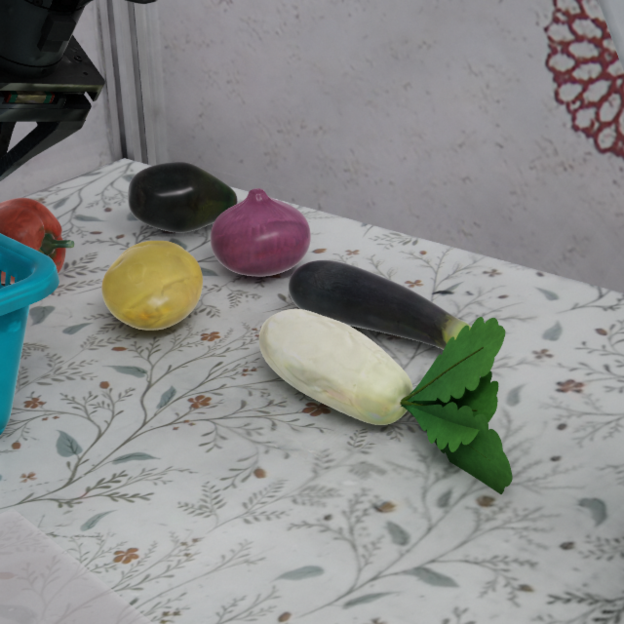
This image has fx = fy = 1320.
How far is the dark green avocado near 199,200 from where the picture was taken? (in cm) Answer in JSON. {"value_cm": 107.4}
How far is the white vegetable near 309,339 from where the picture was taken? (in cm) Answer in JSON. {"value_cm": 82.4}
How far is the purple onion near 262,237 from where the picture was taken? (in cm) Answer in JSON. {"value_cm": 97.8}
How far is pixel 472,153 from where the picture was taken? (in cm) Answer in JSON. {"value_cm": 109.1}
